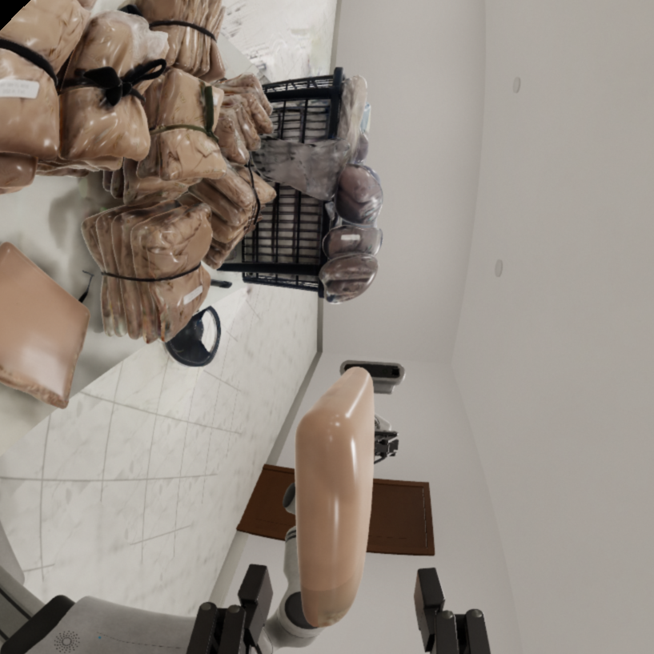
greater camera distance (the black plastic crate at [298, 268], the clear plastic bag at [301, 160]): the black plastic crate
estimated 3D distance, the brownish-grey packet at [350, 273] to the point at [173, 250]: 0.42 metres
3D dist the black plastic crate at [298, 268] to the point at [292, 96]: 0.41 metres
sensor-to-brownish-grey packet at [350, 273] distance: 0.72 metres
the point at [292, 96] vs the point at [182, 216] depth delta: 0.23 metres
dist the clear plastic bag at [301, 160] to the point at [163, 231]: 0.40 metres
